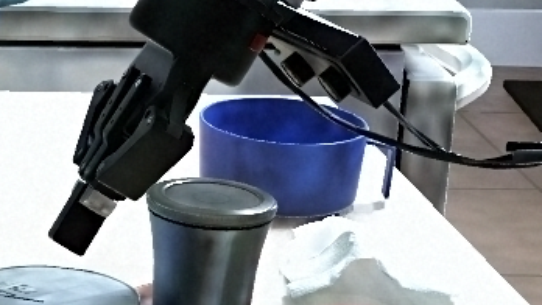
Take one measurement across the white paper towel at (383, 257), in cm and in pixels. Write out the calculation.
Physical span ≈ 10.5 cm
Endpoints: (280, 257), (446, 257)
Apparent span = 446 - 280 = 166 px
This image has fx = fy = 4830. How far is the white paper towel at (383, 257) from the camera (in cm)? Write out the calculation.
Depth = focal length · physical span / apparent span = 4830 · 10.5 / 166 = 305.5 cm
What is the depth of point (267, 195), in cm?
238.6
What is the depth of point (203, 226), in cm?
235.2
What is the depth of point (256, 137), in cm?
311.9
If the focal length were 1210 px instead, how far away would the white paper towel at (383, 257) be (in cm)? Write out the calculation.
Depth = focal length · physical span / apparent span = 1210 · 10.5 / 166 = 76.5 cm
